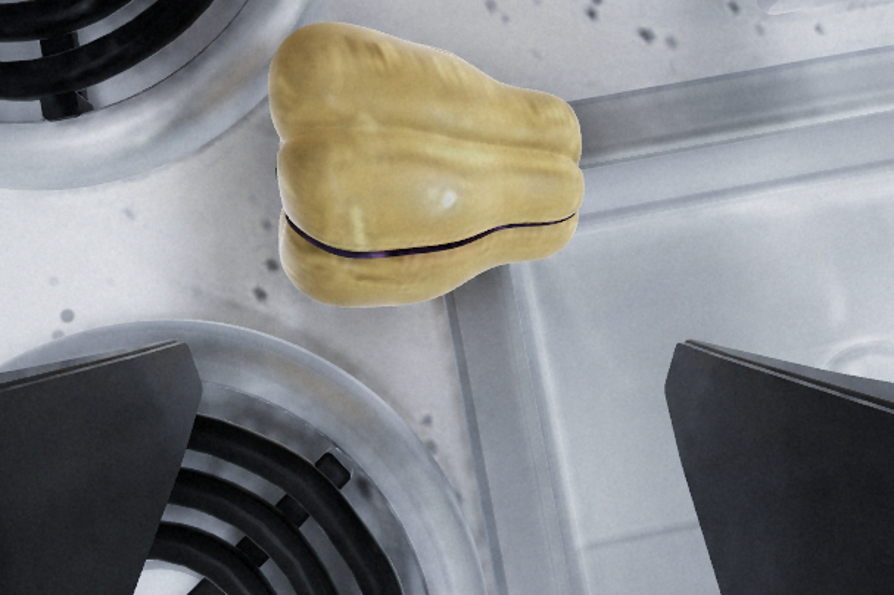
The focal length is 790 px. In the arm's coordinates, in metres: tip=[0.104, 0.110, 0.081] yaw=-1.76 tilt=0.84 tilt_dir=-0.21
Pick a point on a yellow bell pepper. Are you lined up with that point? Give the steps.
Yellow bell pepper: pixel (352, 105)
Where the gripper would land if lowered vertically: (434, 357)
Offset right in the picture ≈ -0.013 m
Offset up in the picture ≈ 0.039 m
Picture right, in the arm's axes = (cos(yaw), sin(yaw)) = (cos(-1.76), sin(-1.76)) = (-0.188, -0.982)
Picture up, in the arm's axes = (-sin(yaw), cos(yaw)) = (0.982, -0.188)
Move = offset right × picture right + offset up × picture up = -0.013 × (-0.188, -0.982) + 0.039 × (0.982, -0.188) = (0.041, 0.005) m
Goal = tip + move = (0.104, 0.110) + (0.041, 0.005) = (0.145, 0.115) m
Distance to move = √(0.041² + 0.005²) = 0.041 m
Lined up (within 0.02 m)? 0.041 ≥ 0.02, so no
